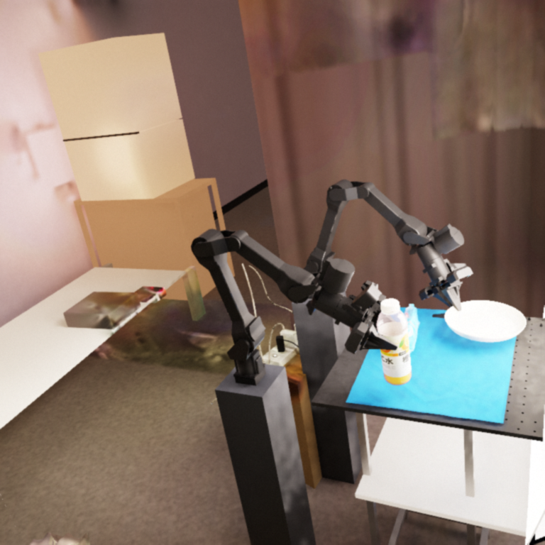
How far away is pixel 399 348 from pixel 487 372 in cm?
26.9

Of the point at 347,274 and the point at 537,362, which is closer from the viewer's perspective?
the point at 347,274

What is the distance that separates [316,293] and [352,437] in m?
0.955

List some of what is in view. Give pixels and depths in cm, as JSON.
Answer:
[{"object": "plate", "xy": [479, 313], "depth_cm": 152.8}, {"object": "orange drink bottle", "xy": [387, 326], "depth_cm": 118.6}]

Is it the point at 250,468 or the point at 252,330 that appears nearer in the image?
the point at 252,330

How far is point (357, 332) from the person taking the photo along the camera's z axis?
115.4 centimetres

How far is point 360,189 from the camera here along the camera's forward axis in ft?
5.213

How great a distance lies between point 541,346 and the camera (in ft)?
4.536

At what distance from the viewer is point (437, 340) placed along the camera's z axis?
1481mm

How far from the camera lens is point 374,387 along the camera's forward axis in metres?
1.332

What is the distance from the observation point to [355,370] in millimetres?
1416

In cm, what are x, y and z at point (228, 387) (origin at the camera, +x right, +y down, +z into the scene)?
(-11.3, 30.0, 143.6)

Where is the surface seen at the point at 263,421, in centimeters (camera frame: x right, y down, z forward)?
(-2.3, 38.1, 140.8)

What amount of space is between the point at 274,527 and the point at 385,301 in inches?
31.13

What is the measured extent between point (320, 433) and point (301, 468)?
42.9 centimetres

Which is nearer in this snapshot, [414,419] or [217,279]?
[414,419]

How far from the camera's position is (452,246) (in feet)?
4.920

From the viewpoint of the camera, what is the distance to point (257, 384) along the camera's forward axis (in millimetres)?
1430
